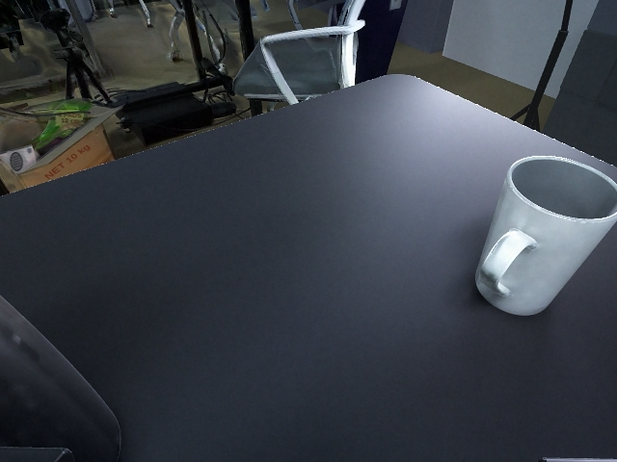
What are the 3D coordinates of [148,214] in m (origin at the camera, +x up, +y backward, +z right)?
(0.020, -0.475, -0.187)

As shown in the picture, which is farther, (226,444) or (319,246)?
(319,246)

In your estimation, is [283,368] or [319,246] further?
[319,246]

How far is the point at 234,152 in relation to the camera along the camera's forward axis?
1.873 feet

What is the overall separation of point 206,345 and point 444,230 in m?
0.281

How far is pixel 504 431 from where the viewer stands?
289mm

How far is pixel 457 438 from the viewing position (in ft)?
0.941

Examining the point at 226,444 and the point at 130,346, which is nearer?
the point at 226,444

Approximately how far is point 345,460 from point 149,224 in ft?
1.061

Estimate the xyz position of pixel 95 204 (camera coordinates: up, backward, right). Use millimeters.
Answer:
(32, -489, -256)

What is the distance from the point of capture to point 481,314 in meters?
0.364

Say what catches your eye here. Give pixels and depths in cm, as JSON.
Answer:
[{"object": "white mug", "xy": [524, 237], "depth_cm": 29.2}]

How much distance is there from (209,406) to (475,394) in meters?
0.208

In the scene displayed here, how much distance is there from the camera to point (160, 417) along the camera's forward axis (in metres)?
0.304

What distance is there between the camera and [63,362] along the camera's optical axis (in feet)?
0.776

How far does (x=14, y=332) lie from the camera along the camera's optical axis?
0.644 ft

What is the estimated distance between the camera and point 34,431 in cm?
20.4

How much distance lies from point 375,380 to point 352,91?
1.782ft
